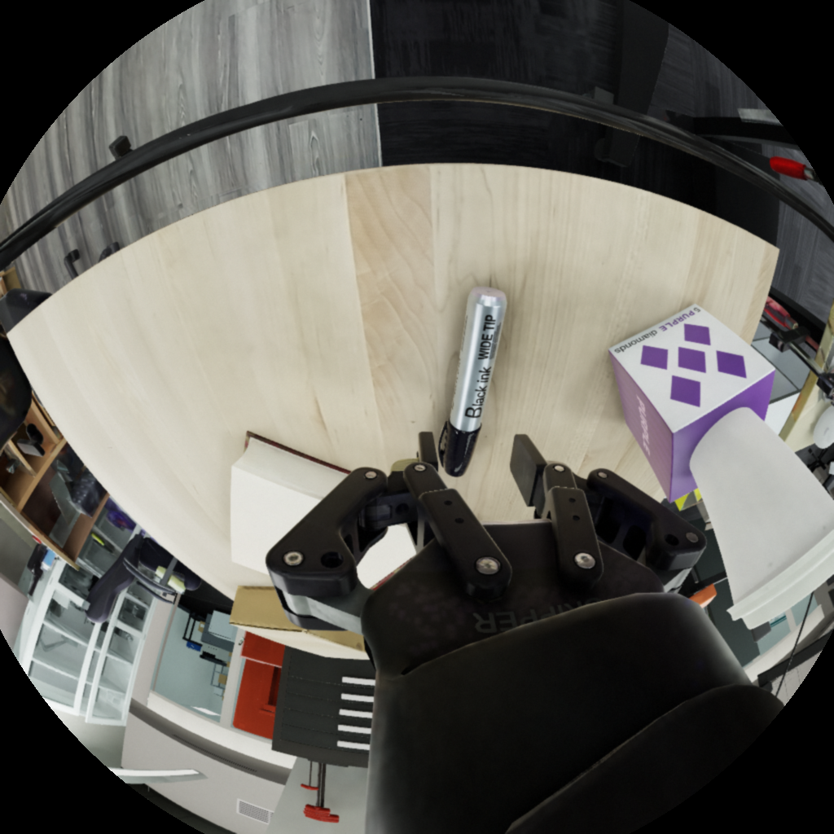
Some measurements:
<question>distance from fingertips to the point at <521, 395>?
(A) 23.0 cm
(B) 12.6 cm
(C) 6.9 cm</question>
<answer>(C) 6.9 cm</answer>
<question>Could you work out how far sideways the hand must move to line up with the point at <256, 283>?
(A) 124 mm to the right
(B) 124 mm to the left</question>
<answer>(B) 124 mm to the left</answer>
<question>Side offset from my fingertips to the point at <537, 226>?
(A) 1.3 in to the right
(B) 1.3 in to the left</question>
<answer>(A) 1.3 in to the right</answer>
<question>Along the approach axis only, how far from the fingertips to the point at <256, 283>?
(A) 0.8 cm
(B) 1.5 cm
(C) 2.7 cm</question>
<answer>(C) 2.7 cm</answer>
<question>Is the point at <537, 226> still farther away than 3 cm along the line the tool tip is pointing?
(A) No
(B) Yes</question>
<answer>(A) No</answer>
